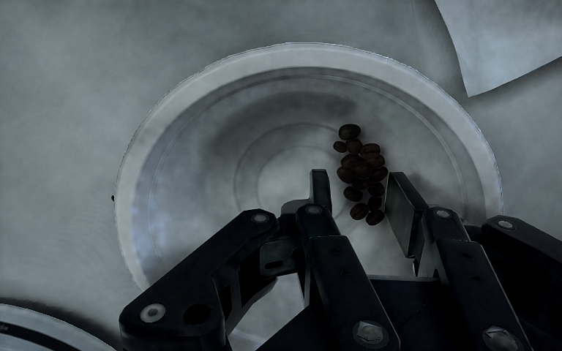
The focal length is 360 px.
Move the jaws to point at the coffee bean at 348,159: how far each way? Answer in cm. Answer: That's 0.2 centimetres left and 0.8 centimetres up.
Robot, is pixel 4,293 under 10 centimetres from your finger tips? (Y/N) Answer: N
What's the hand-relative offset to pixel 315,103? Answer in cm. Answer: The fingertips need to go 1.9 centimetres left, 3.6 centimetres up and 1.9 centimetres forward.
End effector frame, image vertical: up or down toward pixel 519,189? Answer: Move the hand down.
Robot, how far forward along the gripper's pointing direction is the coffee bean at 348,159 from your fingertips? Answer in cm. Answer: Something like 1.6 centimetres.
Left or right: which way must the jaws travel to line up with pixel 519,189? Answer: Pixel 519,189? right.
